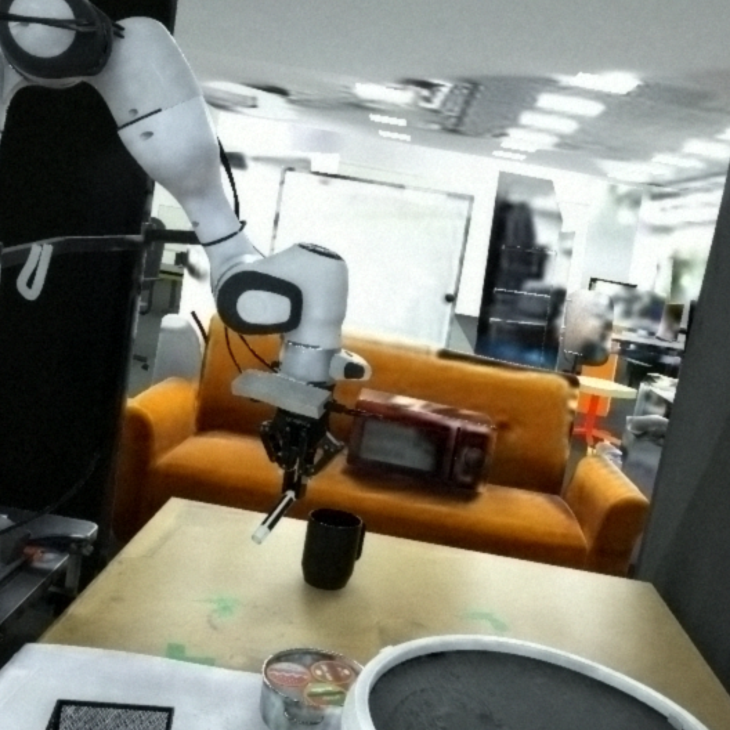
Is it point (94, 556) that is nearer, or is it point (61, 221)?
point (61, 221)

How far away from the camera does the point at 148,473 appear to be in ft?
8.828

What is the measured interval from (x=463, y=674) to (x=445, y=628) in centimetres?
49.8

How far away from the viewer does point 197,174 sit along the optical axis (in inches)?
42.42

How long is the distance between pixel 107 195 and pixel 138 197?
8.6cm

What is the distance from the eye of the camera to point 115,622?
3.578 ft

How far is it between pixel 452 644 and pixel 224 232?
65.8 cm

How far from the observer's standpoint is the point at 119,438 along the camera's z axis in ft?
7.667

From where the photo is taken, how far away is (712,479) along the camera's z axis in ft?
4.641

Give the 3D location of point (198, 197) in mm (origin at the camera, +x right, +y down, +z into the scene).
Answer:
(-223, -225, 1146)

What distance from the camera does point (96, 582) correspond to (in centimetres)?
119.3

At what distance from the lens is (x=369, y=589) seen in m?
1.321

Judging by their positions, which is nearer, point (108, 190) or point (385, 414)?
point (108, 190)

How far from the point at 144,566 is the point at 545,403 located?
2045 millimetres

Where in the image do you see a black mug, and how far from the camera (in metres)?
(326,560), 1.274 metres

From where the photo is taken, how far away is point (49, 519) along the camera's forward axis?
1.357 metres

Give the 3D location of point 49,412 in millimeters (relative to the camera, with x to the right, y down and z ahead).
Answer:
(-862, 130, 2343)

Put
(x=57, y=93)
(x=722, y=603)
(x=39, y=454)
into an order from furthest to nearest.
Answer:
1. (x=39, y=454)
2. (x=57, y=93)
3. (x=722, y=603)
